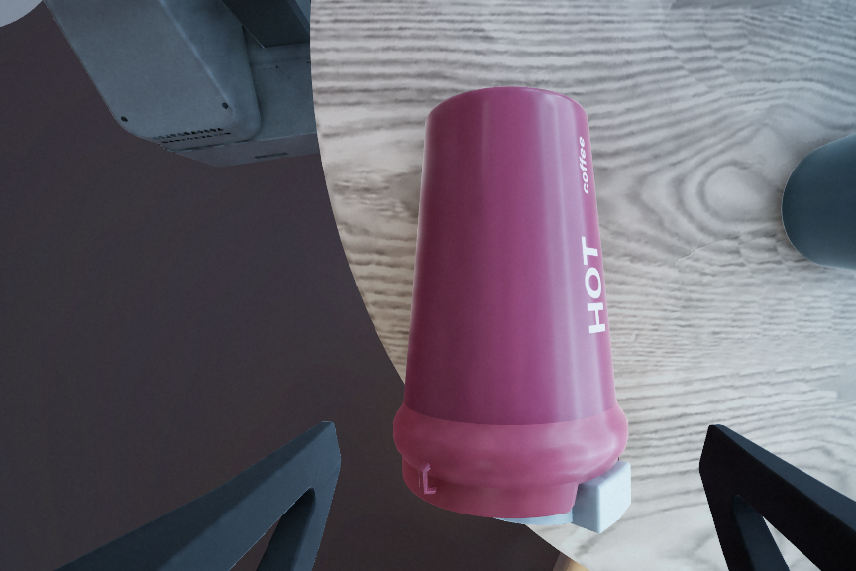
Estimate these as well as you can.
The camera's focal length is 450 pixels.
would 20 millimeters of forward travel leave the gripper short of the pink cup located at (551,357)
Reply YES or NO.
YES
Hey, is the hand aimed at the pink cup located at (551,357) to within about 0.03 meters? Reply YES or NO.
YES
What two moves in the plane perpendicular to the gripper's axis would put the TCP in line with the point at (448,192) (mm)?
left by 22 and up by 46
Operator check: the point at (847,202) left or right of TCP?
right
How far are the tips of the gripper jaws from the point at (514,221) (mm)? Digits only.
66
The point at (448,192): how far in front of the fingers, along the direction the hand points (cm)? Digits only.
6.4
